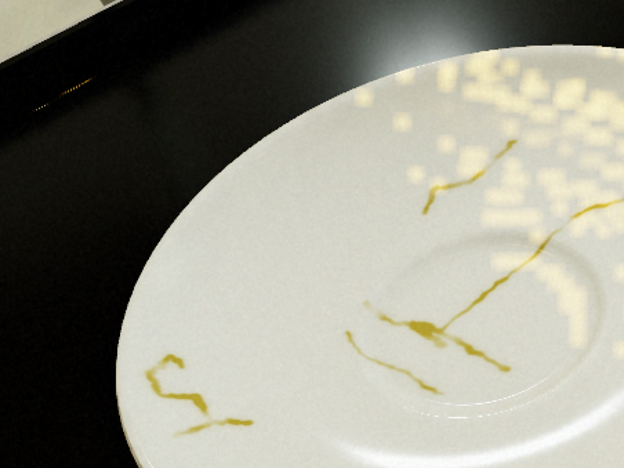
**Question:** Say how far the white saucer at (521, 332) is from the point at (323, 177). In millimetres, please. Answer in JSON.
**Answer:** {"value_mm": 71}

**Question:** Need depth of the white saucer at (521, 332) from the camera. In millimetres, please. Answer in JSON.
**Answer:** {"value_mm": 270}

**Question:** I'd like the distance from the camera to the point at (33, 405). In millimetres, please. Answer in JSON.
**Answer:** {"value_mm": 307}

**Question:** How far is the point at (395, 286) from me, looking through this camera in millimetres? Answer in JSON.
**Answer:** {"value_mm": 292}

**Question:** Length of the straight line joining the point at (591, 28) and the point at (33, 405) in millimetres? Answer in JSON.
**Answer:** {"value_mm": 179}

**Question:** Which is closer to where the photo was taken from, the point at (316, 269) or the point at (591, 28)? Answer in JSON.
**Answer:** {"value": "point at (316, 269)"}

